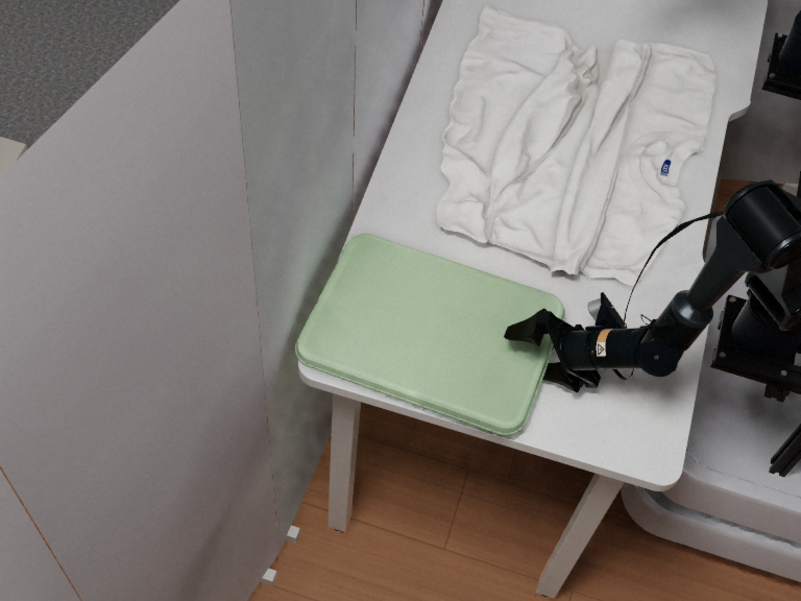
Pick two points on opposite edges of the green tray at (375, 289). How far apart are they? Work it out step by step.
True size ≈ 36.7 cm
Opposite edges: (322, 292), (545, 371)
Apparent size = sqrt((545 - 322)^2 + (371 - 292)^2) = 237 px
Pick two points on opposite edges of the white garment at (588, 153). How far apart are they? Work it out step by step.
True size ≈ 40.7 cm
Opposite edges: (449, 124), (678, 172)
Apparent size = sqrt((678 - 449)^2 + (172 - 124)^2) = 234 px
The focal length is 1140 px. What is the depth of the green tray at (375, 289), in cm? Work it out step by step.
Distance = focal length * true size / apparent size = 1140 * 36.7 / 237 = 176.5 cm
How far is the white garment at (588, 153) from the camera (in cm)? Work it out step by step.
Distance = focal length * true size / apparent size = 1140 * 40.7 / 234 = 198.3 cm
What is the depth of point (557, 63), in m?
2.08
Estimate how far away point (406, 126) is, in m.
2.00
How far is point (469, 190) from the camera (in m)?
1.92
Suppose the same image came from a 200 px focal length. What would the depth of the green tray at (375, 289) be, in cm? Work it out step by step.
Distance = focal length * true size / apparent size = 200 * 36.7 / 237 = 31.0 cm
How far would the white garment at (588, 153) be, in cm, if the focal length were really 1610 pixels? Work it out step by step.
Distance = focal length * true size / apparent size = 1610 * 40.7 / 234 = 280.0 cm
